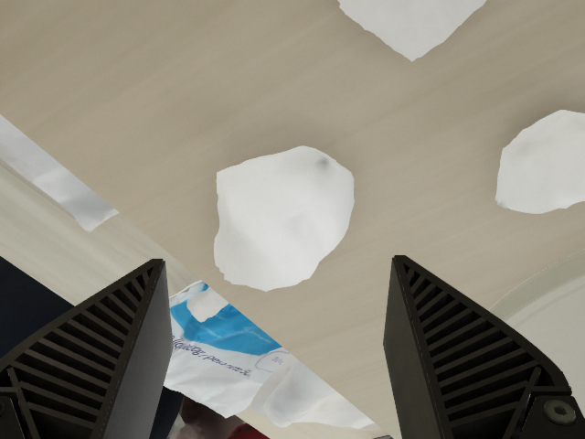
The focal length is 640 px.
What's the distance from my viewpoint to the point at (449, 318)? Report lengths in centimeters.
13.1cm.

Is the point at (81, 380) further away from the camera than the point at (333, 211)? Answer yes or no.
No.

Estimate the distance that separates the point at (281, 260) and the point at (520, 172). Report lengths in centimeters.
6.7cm.

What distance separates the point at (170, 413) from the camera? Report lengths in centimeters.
93.7cm.

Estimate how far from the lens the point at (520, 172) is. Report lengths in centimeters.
16.0cm.

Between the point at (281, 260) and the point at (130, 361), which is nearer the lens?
The point at (130, 361).

